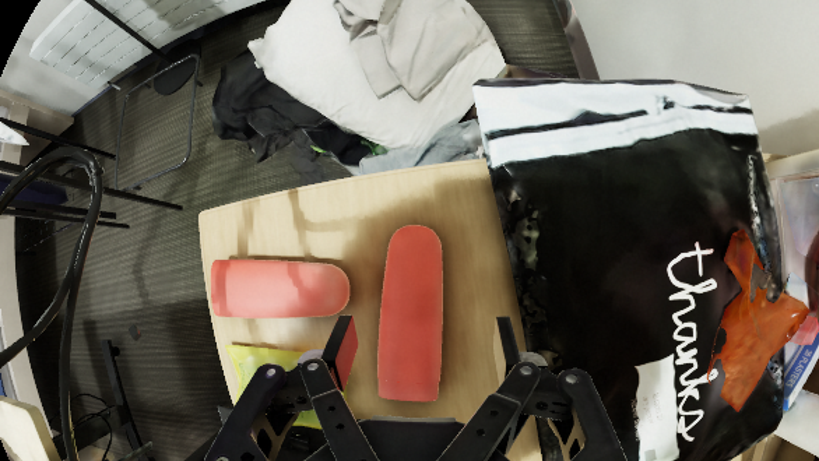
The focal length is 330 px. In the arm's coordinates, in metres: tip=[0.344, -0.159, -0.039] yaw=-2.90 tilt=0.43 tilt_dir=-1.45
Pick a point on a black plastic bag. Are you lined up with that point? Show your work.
Black plastic bag: at (614, 166)
Going straight down, the gripper lands at: (425, 313)
Gap right in the image ~ 0.132 m
Gap up in the image ~ 0.099 m
Image right, in the arm's axes = (cos(yaw), sin(yaw)) = (cos(-2.90), sin(-2.90)) = (-0.971, -0.239)
Image up, in the arm's axes = (-sin(yaw), cos(yaw)) = (0.239, -0.971)
Move = gap right * image right + gap up * image up = 0.132 * (-0.971, -0.239) + 0.099 * (0.239, -0.971) = (-0.105, -0.128) m
New position = tip + move = (0.344, -0.159) + (-0.105, -0.128) = (0.239, -0.287) m
Distance to move = sqrt((-0.105)**2 + (-0.128)**2) = 0.166 m
Lined up (within 0.02 m)? 0.166 >= 0.02, so no
